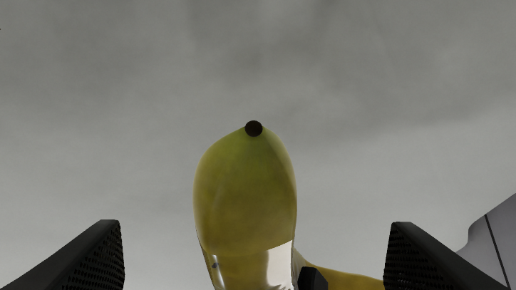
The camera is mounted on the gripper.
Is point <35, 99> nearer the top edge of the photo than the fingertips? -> yes
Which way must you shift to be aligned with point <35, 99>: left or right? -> left
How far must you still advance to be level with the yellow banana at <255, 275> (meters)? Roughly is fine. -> 0.01 m
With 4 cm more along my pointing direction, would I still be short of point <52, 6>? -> yes
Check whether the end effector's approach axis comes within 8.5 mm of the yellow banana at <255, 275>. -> no
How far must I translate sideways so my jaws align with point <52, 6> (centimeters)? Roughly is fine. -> 9 cm left
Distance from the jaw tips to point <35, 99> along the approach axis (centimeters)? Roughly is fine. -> 13 cm
